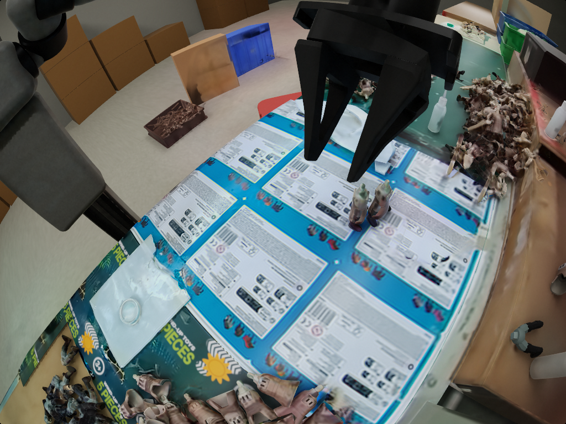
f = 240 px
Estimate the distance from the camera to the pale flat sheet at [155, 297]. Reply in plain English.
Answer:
It's roughly 254 millimetres from the lens.
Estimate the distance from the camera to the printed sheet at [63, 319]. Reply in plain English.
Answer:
It's roughly 243 millimetres from the lens.
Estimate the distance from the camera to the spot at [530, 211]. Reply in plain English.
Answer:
It's roughly 191 millimetres from the lens.
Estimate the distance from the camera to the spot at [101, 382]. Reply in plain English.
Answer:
It's roughly 196 millimetres from the lens.
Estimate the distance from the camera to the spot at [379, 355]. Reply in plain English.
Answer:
It's roughly 196 millimetres from the lens.
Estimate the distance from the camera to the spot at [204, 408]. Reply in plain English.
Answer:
It's roughly 174 millimetres from the lens.
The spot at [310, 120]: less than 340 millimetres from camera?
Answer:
Yes
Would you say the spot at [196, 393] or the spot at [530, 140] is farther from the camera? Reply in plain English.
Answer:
I'd go with the spot at [530, 140].
